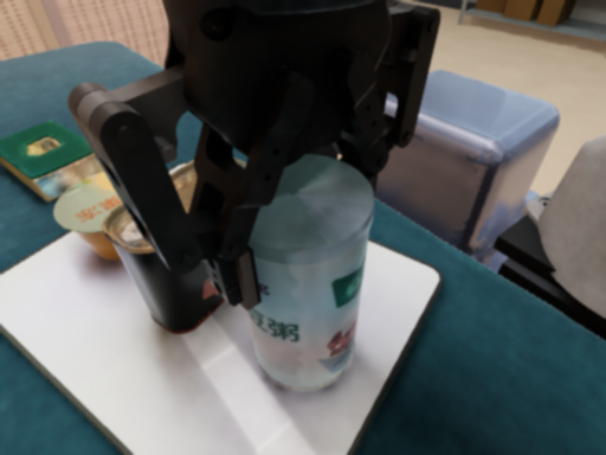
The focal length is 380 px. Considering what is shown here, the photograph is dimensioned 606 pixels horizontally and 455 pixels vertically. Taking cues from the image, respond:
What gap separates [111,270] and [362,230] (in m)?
0.241

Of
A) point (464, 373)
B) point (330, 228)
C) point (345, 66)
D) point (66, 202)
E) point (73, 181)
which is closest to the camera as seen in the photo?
point (345, 66)

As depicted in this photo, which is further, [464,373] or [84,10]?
[84,10]

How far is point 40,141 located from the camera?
0.426 metres

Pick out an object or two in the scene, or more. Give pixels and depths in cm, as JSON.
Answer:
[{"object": "food can", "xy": [298, 357], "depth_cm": 20.0}]

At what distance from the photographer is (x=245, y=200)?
4.88 inches

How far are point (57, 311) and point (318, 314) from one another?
0.219m

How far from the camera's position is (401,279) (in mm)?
298

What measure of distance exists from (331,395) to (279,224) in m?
0.133

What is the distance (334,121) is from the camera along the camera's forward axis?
142mm

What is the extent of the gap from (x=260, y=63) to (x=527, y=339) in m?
0.259

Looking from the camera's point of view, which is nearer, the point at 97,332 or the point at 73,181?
the point at 97,332

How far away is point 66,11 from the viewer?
101.5cm

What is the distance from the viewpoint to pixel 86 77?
0.639m

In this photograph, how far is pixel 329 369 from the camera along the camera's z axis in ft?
0.708

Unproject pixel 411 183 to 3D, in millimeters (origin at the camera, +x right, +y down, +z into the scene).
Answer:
(148, -61, 520)

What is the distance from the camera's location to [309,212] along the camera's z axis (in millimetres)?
158

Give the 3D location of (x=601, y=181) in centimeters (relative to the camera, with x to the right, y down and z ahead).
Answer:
(20.6, -3.1, 26.3)
